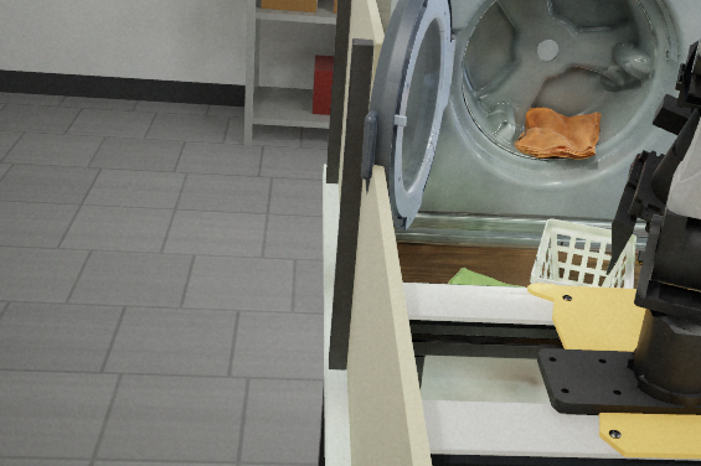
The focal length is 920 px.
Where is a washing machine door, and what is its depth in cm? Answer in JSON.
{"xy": [407, 124], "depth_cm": 85.0}
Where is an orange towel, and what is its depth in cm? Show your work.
Position in the image: (542, 134)
Opposite edges: (525, 130), (597, 137)
Span in pixels = √((597 − 525)² + (137 − 130)²) = 72 px
True span ≈ 8.9 cm
Depth = focal length × true span / span in pixels = 920 × 8.9 / 72 = 113.7 cm
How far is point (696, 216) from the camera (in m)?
0.64
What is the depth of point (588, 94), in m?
1.17
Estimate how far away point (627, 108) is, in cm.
111.1
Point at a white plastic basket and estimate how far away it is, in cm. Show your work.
Position in the image: (598, 234)
Opposite edges: (538, 251), (634, 258)
Span in pixels = √((634 − 538)² + (258 − 251)²) = 96 px
True span ≈ 10.3 cm
Depth = focal length × true span / span in pixels = 920 × 10.3 / 96 = 98.7 cm
